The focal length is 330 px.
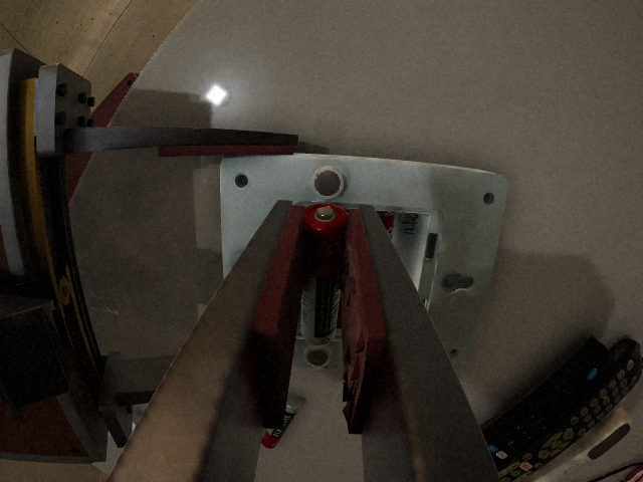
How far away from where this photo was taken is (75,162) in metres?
0.579

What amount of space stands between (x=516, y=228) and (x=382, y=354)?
0.131 metres

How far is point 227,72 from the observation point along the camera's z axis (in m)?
0.116

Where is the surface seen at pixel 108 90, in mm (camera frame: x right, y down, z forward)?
(-686, -483, 810)

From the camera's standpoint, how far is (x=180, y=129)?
0.276ft

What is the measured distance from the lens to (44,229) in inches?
2.78

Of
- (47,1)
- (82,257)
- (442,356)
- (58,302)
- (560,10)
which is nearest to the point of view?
(442,356)

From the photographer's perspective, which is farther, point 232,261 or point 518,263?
point 518,263

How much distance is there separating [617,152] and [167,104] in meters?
0.225

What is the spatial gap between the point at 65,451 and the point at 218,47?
7.02 inches

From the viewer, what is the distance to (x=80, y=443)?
85mm

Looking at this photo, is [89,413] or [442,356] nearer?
[442,356]

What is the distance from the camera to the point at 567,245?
0.134 m

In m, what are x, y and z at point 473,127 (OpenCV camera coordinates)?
(0.064, -0.048, 0.120)

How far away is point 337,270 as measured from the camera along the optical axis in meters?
0.074

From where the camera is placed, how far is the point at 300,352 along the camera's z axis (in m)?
0.121

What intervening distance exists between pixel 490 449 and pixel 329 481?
115mm

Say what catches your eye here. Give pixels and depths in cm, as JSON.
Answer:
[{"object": "small black remote", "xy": [497, 439], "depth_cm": 15.3}, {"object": "large black remote", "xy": [533, 460], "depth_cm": 16.1}]
